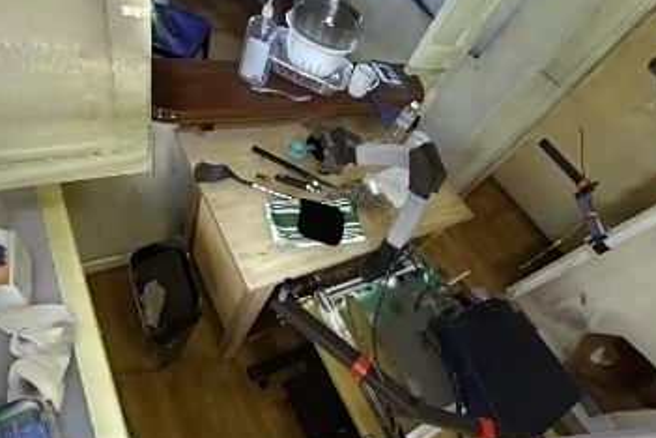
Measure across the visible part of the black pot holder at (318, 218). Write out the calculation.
True size ≈ 15.7 cm
Edges: (299, 215), (343, 230)
Size in the image = √((343 - 299)² + (230 - 215)²) = 46 px
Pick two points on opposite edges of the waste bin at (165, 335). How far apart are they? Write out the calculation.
True size ≈ 21.1 cm
Edges: (138, 311), (199, 292)
Size in the image = √((199 - 138)² + (311 - 292)²) = 64 px
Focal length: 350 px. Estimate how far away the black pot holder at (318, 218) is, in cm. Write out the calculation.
Depth = focal length × true size / size in the image = 350 × 15.7 / 46 = 119.5 cm
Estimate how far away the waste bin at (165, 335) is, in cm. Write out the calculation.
Depth = focal length × true size / size in the image = 350 × 21.1 / 64 = 115.4 cm
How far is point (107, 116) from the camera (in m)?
0.547
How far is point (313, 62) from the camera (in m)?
1.225
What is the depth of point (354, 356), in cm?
48.1
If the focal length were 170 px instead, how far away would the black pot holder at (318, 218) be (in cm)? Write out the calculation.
Depth = focal length × true size / size in the image = 170 × 15.7 / 46 = 58.0 cm
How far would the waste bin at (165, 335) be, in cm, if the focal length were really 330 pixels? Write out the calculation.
Depth = focal length × true size / size in the image = 330 × 21.1 / 64 = 108.8 cm
